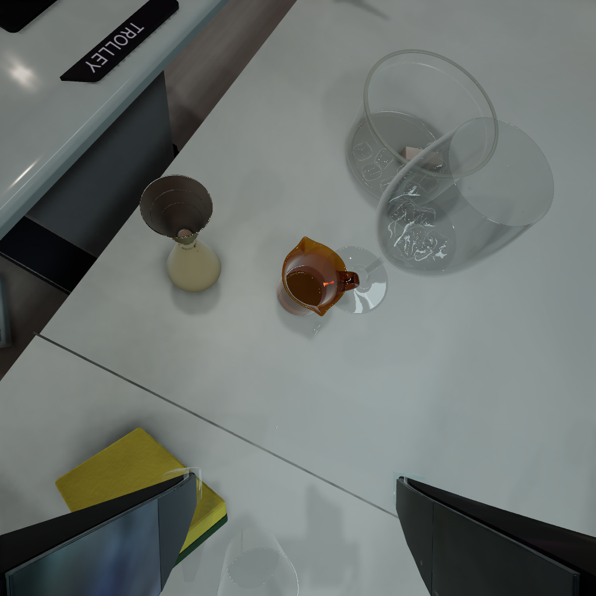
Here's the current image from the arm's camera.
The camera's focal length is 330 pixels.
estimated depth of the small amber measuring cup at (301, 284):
32.9 centimeters
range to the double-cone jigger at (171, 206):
23.5 centimeters
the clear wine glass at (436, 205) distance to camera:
17.3 centimeters
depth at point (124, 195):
72.5 centimeters
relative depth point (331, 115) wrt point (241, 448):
10.5 centimeters
